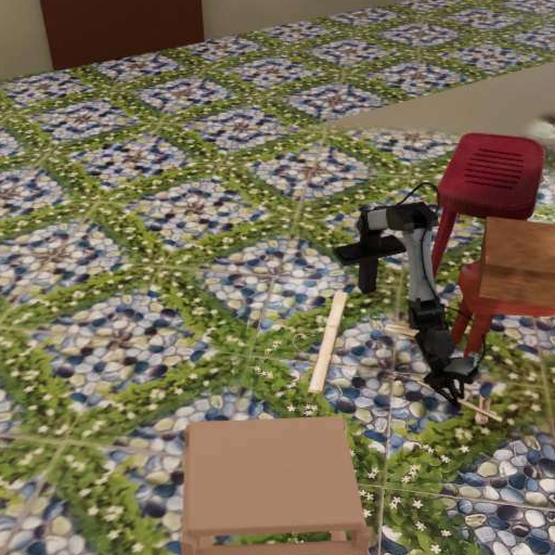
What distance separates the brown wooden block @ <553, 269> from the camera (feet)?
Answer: 5.6 ft
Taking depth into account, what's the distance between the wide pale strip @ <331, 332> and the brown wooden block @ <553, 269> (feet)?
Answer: 2.1 ft
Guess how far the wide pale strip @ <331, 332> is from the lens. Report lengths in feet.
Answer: 6.8 ft
